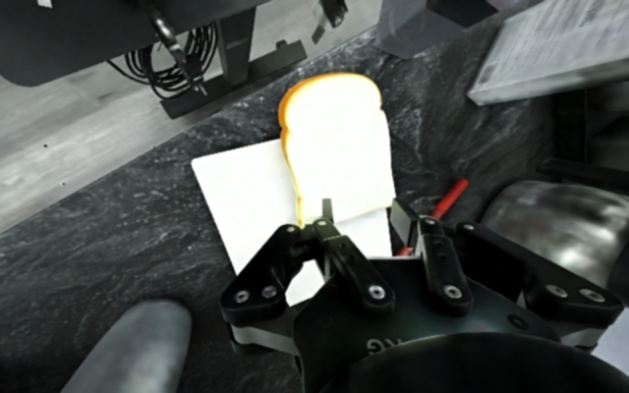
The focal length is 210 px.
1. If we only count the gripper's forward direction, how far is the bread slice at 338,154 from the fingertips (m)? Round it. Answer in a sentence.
The along-axis distance from the fingertips to the bread slice at 338,154 works out to 0.03 meters.
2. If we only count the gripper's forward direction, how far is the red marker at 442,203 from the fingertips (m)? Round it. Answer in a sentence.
The along-axis distance from the fingertips to the red marker at 442,203 works out to 0.11 meters.
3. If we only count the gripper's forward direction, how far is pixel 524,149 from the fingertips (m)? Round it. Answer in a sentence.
The along-axis distance from the fingertips to pixel 524,149 works out to 0.18 meters.
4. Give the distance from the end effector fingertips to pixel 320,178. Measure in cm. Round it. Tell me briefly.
Pixel 320,178 is located 5 centimeters from the end effector's fingertips.
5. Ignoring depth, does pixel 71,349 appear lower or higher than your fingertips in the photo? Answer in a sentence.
Pixel 71,349 is lower in the photo.
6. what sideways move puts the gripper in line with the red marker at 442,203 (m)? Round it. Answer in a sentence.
To line the gripper up with the red marker at 442,203, it needs to move 0.14 meters right.
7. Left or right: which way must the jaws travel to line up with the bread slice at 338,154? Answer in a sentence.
Measured against the claw, the bread slice at 338,154 lies left.
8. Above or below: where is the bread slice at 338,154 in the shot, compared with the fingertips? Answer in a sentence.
The bread slice at 338,154 appears above the fingertips in the shot.
